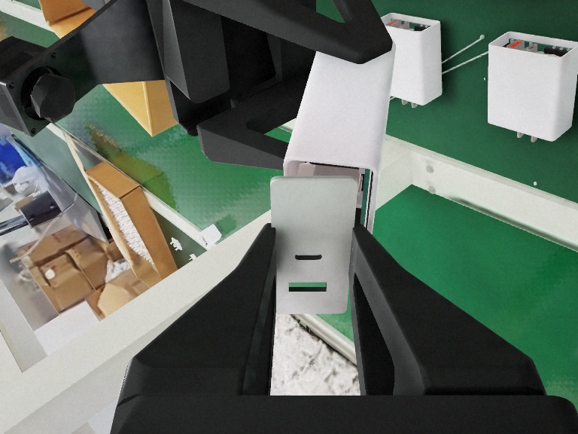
Q1. How far off is the white charger shell seen at column 516, row 80 from the white faceplate seen at column 330, row 206 (cm)? Digits only.
A1. 29.0

Q2. What's the straight distance from the spot at pixel column 416, row 365 over to the spot at pixel column 256, row 245 (cm)? Digits only.
A2. 6.0

Q3. The spot at pixel column 485, row 142 to the spot at pixel column 509, row 399, how far (cm)? Digits only.
A3. 41.8

Q4. camera to the spot at pixel column 190, row 248 distance pls
(in cm) Digits only.
A4. 139.2

Q5. Estimate how far from the lens the white charger shell seen at column 516, row 80 is. (in cm) Digits only.
A5. 38.5

Q6. Does the gap between the lens and the white faceplate seen at column 330, row 206 exceed 10 centimeters? (Y/N)
A6. Y

Q7. How far is the spot at pixel column 416, row 365 from where the picture was taken (cm)? Digits only.
A7. 9.1

Q8. What is the Euclidean distance between the spot at pixel column 190, row 248 and the spot at pixel column 238, row 120 (cm)? Digits only.
A8. 117.3

